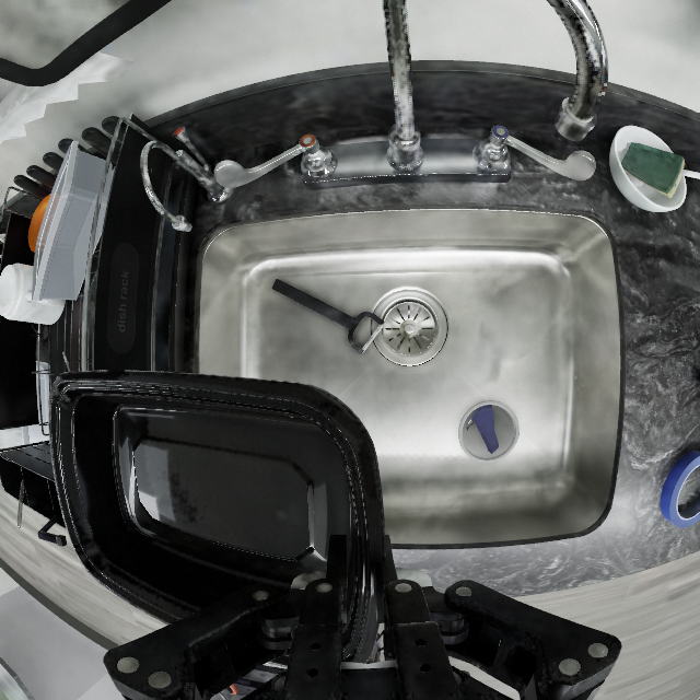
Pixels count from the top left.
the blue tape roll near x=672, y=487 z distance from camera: 282 millimeters
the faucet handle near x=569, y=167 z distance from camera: 259 millimeters
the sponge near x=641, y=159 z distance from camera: 277 millimeters
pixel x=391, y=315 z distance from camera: 525 millimeters
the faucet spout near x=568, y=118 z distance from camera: 139 millimeters
